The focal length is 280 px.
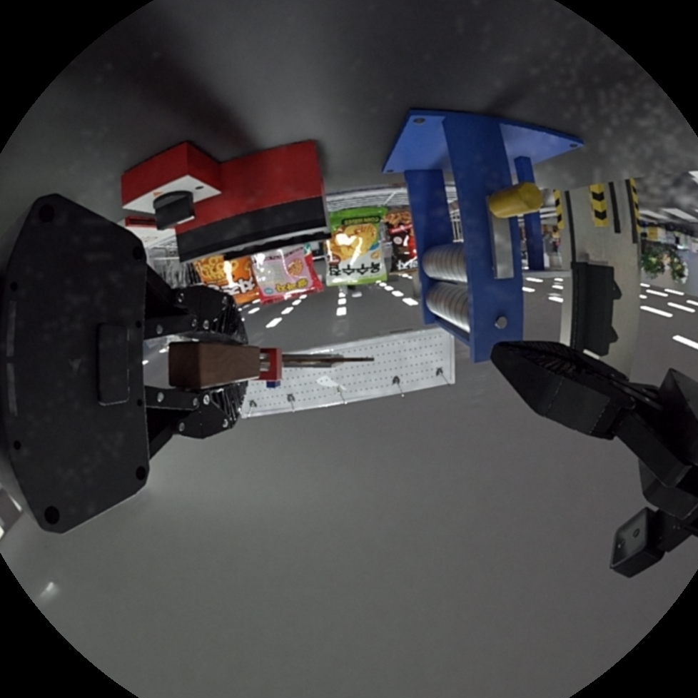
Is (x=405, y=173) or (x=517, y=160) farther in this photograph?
(x=405, y=173)

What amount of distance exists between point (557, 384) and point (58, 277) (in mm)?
192

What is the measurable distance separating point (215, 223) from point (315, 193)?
3.81 inches

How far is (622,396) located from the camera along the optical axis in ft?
0.31

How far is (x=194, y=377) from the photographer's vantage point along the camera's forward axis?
0.407 feet

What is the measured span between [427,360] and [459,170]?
0.68 metres

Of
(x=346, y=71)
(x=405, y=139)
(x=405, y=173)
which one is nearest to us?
(x=346, y=71)

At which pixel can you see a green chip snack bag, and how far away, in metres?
(342,257), 0.662 metres

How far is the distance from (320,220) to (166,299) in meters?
0.16

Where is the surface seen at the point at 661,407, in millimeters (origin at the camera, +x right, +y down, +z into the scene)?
(175, 32, 83)

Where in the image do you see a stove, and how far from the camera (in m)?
[198,193], 0.198 m

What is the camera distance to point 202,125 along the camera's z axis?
0.442 feet

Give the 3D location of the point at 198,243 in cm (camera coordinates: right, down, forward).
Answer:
(-14.5, -10.1, 22.9)

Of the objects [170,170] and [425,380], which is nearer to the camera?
[170,170]

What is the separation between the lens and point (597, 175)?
0.25 meters

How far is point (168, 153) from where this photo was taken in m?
0.15

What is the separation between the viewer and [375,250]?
2.134ft

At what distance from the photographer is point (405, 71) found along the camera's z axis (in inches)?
4.38

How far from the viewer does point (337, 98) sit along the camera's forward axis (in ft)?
0.46

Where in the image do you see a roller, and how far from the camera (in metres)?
(489, 251), 0.196 metres
